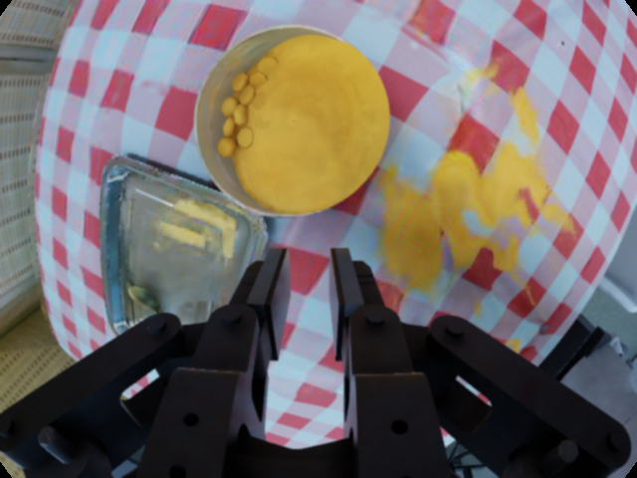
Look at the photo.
How far from the camera would you say the point at column 580, row 368 is (inches)?
Answer:
9.2 in.
Depth check: is the dark spoon at column 139, row 296 in front of the point at column 424, row 178 from the camera's point of view?
Answer:
Nope.
Taking 4.8 in as the threshold, is the beige bowl at column 206, row 138 beyond it from the camera?
Answer:
Yep.
Guess how far the point at column 210, row 272 is from the lens. In inches, please.
Answer:
9.5 in.
Which lies at the greater depth: the point at column 262, row 242 or the point at column 327, row 432?
Answer:
The point at column 327, row 432.
